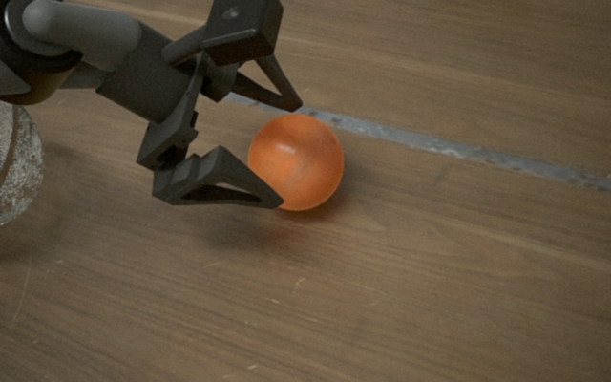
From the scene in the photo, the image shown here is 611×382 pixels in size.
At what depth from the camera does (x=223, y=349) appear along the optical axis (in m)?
0.49

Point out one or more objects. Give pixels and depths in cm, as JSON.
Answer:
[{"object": "orange", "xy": [297, 174], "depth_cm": 51.2}, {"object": "silver sieve", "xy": [21, 112], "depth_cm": 56.3}]

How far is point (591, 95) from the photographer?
60.5cm

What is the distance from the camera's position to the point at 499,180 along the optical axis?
1.819 feet

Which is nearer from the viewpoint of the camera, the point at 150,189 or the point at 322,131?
the point at 322,131

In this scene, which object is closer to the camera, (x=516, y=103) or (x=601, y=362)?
(x=601, y=362)

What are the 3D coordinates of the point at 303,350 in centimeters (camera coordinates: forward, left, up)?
(47.6, 0.2, -10.9)

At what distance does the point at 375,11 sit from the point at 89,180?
34.2 cm

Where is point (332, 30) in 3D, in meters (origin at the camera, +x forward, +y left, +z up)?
(0.729, -0.028, 0.167)

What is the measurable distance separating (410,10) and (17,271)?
0.46 meters

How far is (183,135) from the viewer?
0.45 metres

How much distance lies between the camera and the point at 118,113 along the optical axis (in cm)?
68.7

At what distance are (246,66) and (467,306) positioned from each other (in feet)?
1.15

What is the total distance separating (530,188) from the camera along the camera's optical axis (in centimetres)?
54.4

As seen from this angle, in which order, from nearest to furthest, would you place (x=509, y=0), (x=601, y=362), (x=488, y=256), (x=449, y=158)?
(x=601, y=362)
(x=488, y=256)
(x=449, y=158)
(x=509, y=0)

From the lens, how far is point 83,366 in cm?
49.4

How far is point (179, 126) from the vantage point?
17.45 inches

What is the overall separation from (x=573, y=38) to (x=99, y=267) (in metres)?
0.47
